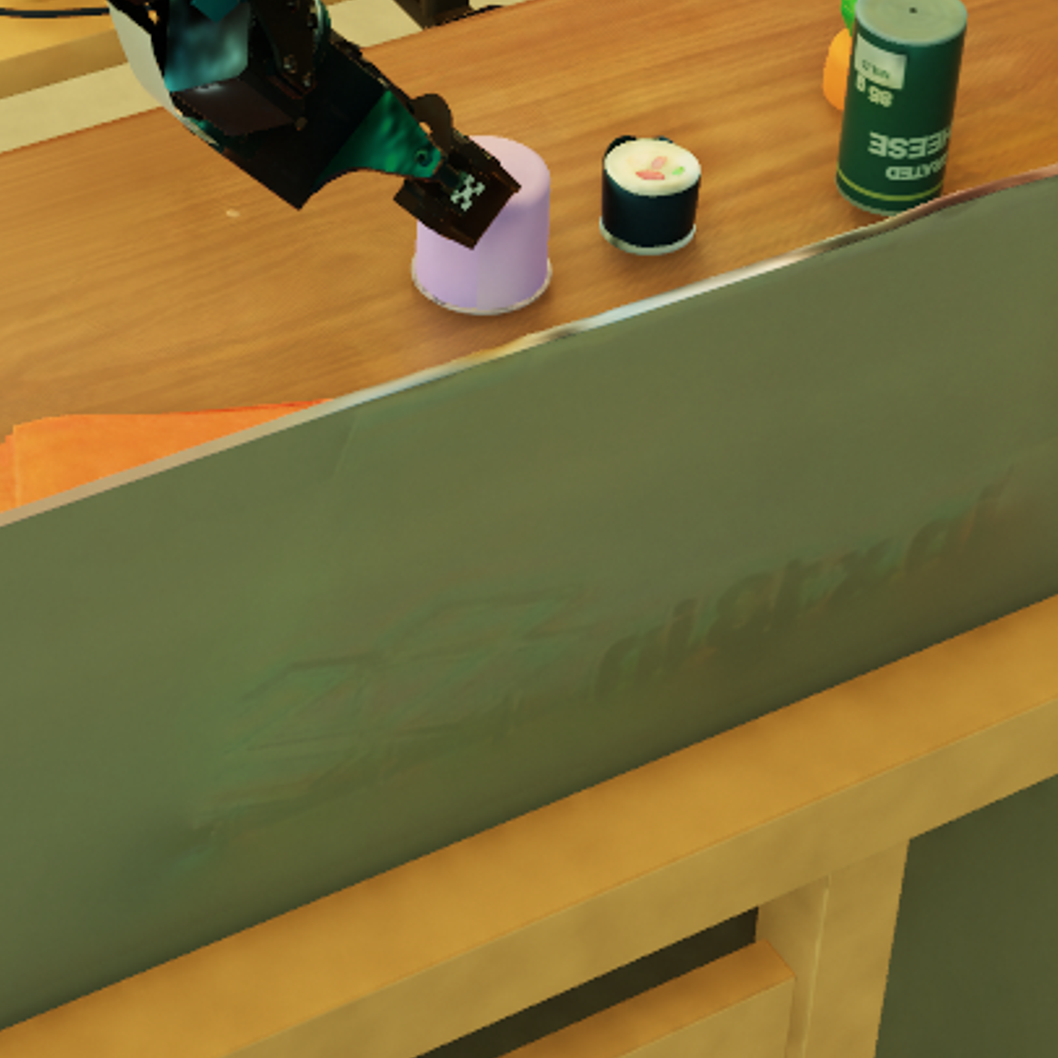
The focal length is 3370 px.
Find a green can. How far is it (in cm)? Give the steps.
Location: (892, 22)
Endpoints: (844, 91), (956, 105)
Apparent size = sqrt((956 - 844)**2 + (105 - 91)**2) = 113 px
Physical size ~ 4.0 cm
Depth = focal length * physical size / apparent size = 3370 * 4.0 / 113 = 119.3 cm
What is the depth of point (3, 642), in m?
0.867
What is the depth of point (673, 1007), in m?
1.124
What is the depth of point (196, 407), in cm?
112.6
